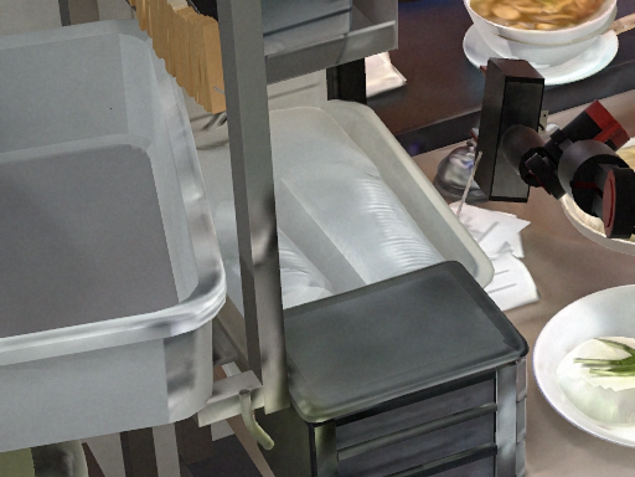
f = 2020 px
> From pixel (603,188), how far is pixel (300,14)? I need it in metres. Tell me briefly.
The straight-line distance between pixel (603,188) and pixel (300,14) is 0.4 m.
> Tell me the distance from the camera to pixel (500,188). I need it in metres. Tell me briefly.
The z-distance from the camera to pixel (500,188) is 2.2 m.
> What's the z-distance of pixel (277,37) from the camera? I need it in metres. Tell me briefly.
The z-distance from the camera to pixel (277,37) is 2.0 m.
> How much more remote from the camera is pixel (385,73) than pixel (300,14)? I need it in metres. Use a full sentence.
Along the depth axis, pixel (385,73) lies beyond pixel (300,14) by 0.5 m.
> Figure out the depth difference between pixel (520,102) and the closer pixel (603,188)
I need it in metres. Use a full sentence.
Subtracting the depth of pixel (603,188) from that of pixel (520,102) gives 0.4 m.
